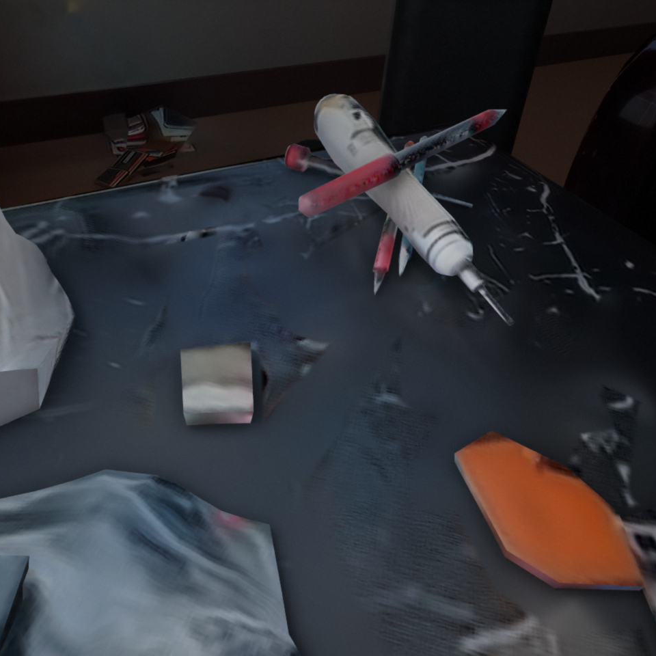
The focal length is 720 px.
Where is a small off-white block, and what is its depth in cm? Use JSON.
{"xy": [229, 383], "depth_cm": 31.0}
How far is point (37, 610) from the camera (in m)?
0.218
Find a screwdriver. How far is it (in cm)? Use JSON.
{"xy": [301, 157], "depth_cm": 47.1}
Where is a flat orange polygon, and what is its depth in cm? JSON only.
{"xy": [562, 528], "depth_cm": 27.6}
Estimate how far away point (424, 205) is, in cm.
39.2
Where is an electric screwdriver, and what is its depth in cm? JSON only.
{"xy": [452, 245], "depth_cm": 37.3}
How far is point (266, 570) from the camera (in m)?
0.249
